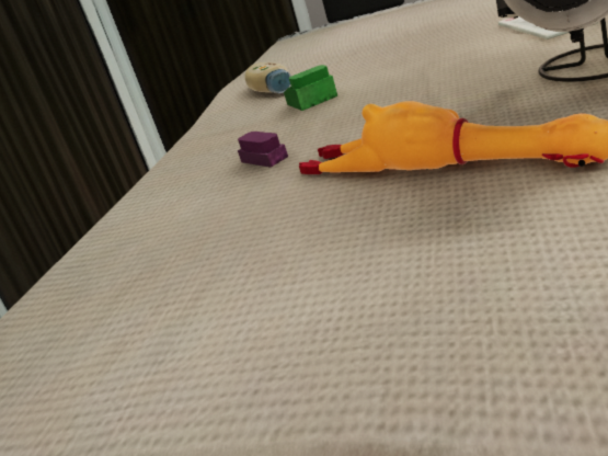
Q: Say the depth of the purple toy block located at x=267, y=143.
A) 278 cm B) 146 cm C) 76 cm
A: C
Q: distance camera the surface at x=406, y=235
A) 33 cm B) 87 cm C) 142 cm D) 54 cm
A: D
Q: What depth would a depth sensor at the camera report for the orange rubber chicken located at x=399, y=140?
A) 38 cm B) 61 cm
A: B
Q: Estimate the extra distance from the camera to the surface at x=96, y=304 compared with the surface at x=574, y=424.
A) 52 cm B) 107 cm C) 25 cm
A: C
